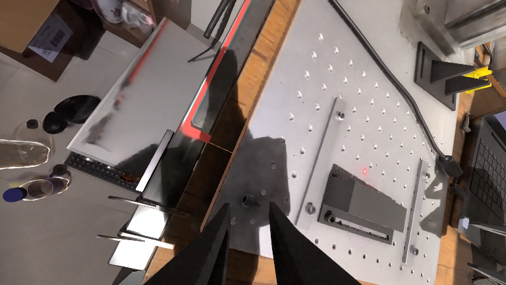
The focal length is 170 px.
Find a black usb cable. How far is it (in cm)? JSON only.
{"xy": [451, 169], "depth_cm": 25.3}
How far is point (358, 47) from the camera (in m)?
0.208
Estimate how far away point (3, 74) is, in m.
0.645
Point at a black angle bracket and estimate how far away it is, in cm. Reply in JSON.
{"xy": [350, 197], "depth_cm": 14.7}
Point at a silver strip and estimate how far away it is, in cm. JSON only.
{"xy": [321, 169], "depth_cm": 16.9}
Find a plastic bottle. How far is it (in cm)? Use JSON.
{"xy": [10, 152], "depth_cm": 51.6}
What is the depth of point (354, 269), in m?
0.184
